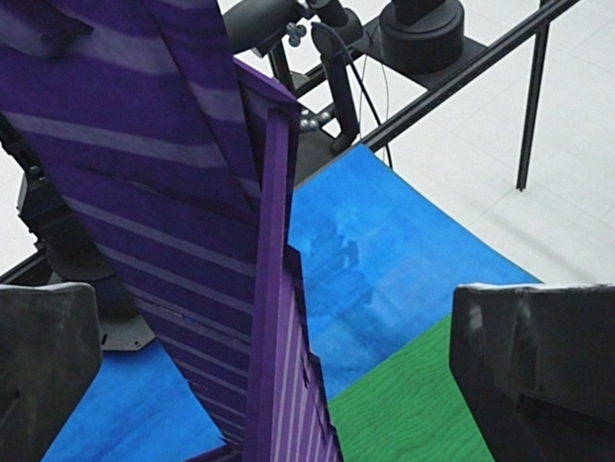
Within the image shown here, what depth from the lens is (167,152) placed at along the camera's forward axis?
13.9 centimetres

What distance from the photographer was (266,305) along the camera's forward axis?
9.6 cm

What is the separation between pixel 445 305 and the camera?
2.129ft

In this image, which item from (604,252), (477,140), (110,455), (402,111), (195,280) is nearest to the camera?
(195,280)

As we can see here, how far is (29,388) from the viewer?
0.071 m

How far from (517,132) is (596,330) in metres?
1.841

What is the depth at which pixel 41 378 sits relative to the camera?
7.4 centimetres

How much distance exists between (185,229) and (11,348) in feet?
0.326

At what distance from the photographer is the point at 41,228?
0.601 m

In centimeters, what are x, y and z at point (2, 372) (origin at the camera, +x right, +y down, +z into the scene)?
(-3.3, 1.5, 6.6)

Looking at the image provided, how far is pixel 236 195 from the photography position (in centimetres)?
14.3

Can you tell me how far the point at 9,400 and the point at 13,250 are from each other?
6.521 feet

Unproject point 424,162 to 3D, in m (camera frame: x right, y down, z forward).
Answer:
(0.344, -0.202, 1.765)

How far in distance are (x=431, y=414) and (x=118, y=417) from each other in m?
0.335

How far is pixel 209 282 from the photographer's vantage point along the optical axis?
0.618 ft

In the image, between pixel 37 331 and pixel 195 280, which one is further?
pixel 195 280

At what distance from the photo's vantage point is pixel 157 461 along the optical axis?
603 mm

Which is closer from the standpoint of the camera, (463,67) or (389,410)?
(389,410)

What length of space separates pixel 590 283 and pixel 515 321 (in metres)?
1.520

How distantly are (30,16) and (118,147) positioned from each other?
3.7 centimetres

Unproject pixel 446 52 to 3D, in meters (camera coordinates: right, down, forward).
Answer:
(0.191, -0.245, 0.826)

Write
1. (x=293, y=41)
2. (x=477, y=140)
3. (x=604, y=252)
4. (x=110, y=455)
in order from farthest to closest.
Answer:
(x=477, y=140)
(x=604, y=252)
(x=293, y=41)
(x=110, y=455)

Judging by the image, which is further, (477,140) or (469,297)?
(477,140)
